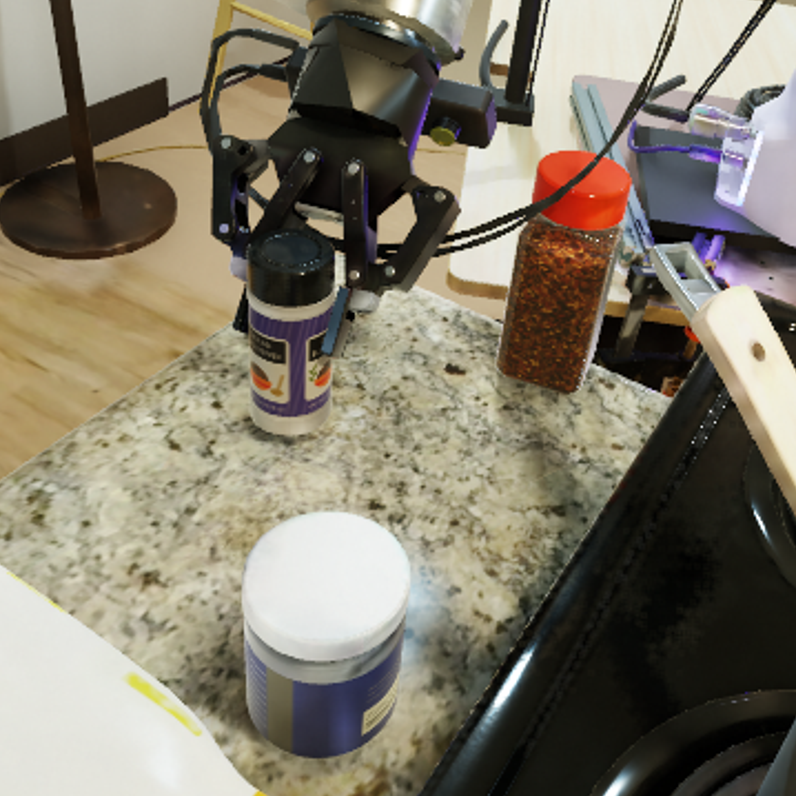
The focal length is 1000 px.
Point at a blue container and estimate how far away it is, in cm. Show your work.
Position in the image: (353, 717)
Edges: (246, 687), (399, 685)
Span in pixels = √((399 - 246)² + (687 - 685)²) = 153 px
True span ≈ 6.2 cm
Distance from the camera = focal length × true span / span in pixels = 1000 × 6.2 / 153 = 40.5 cm
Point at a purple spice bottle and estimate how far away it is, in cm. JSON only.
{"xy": [300, 391], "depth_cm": 53.8}
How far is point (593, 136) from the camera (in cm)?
107.9
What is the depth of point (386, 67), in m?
0.53
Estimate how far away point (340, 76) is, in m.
0.52
